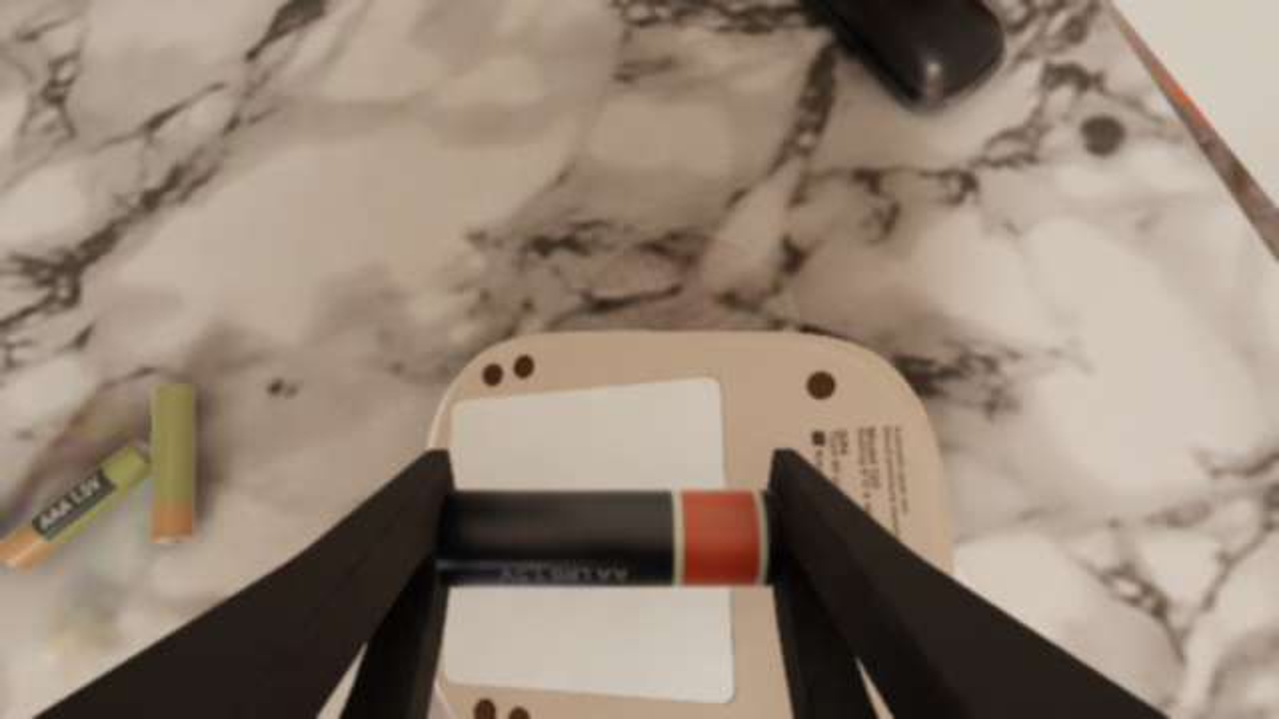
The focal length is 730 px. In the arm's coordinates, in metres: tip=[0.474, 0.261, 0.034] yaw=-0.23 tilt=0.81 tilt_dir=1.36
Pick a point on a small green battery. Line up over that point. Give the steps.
Small green battery: pixel (20, 546)
Going straight down, the gripper lands at: (619, 493)
Offset right in the image: about -0.161 m
Offset up in the image: about -0.012 m
Image right, in the arm's axes = (cos(yaw), sin(yaw)) = (cos(-0.23), sin(-0.23)) = (0.974, -0.228)
Image up, in the arm's axes = (-sin(yaw), cos(yaw)) = (0.228, 0.974)
Move = offset right * image right + offset up * image up = -0.161 * (0.974, -0.228) + (-0.012) * (0.228, 0.974) = (-0.160, 0.025) m
Target = tip + move = (0.474, 0.261) + (-0.160, 0.025) = (0.314, 0.286) m
Distance to move = sqrt((-0.160)^2 + 0.025^2) = 0.162 m
Already lined up (within 0.02 m)? 0.162 >= 0.02, so no
